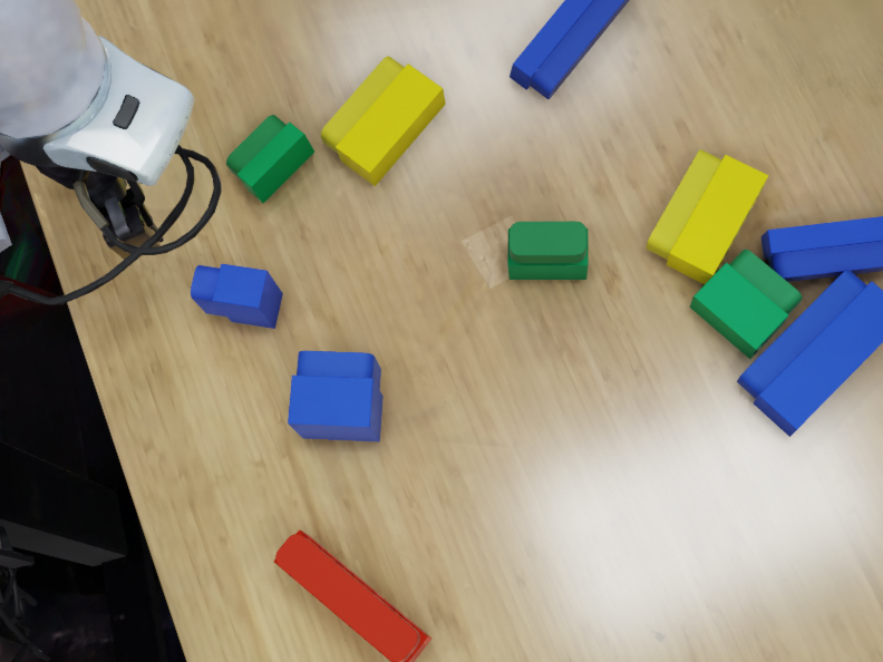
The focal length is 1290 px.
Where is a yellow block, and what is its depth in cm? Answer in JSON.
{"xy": [714, 215], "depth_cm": 102.3}
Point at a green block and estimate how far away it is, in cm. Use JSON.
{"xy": [558, 254], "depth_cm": 100.1}
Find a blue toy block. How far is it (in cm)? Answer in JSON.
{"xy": [355, 407], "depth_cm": 98.1}
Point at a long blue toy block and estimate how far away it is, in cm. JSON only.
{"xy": [840, 252], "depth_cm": 100.8}
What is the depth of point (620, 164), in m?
1.076
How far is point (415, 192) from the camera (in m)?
1.089
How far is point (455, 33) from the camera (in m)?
1.122
